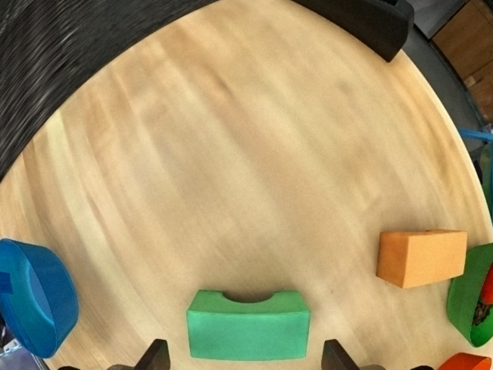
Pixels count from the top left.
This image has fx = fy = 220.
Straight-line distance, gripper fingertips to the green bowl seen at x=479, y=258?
228 mm
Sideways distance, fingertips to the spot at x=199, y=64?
left by 40 mm
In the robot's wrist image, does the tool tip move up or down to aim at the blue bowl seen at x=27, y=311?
down
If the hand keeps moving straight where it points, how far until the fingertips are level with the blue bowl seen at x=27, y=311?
30 mm
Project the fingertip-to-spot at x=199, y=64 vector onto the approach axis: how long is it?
43 mm
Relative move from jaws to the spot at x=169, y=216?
left by 58 mm, then up by 77 mm, then forward by 44 mm
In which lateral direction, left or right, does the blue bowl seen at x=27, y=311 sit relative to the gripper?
left
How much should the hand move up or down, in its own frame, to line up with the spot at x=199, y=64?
up by 207 mm
